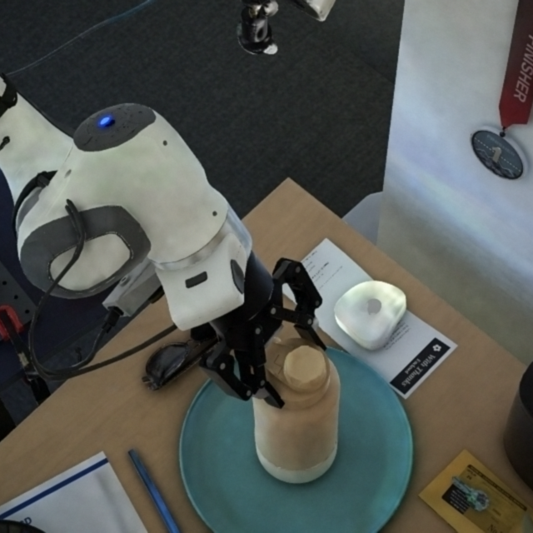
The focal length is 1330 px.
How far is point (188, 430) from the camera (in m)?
1.534
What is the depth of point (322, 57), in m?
2.738
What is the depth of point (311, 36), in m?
2.763
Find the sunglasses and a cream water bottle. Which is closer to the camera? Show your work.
Sunglasses: pixel (171, 351), depth ≈ 157.8 cm
Cream water bottle: pixel (288, 435), depth ≈ 137.2 cm
Depths: 137.2 < 157.8
Closer: cream water bottle
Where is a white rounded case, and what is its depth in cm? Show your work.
Location: (367, 309)
Edges: (352, 338), (384, 283)
Size in pixels = √((384 − 352)² + (338 − 283)²) = 64 px
True size ≈ 7.8 cm
Depth = focal length × true size / size in pixels = 1330 × 7.8 / 64 = 162.1 cm
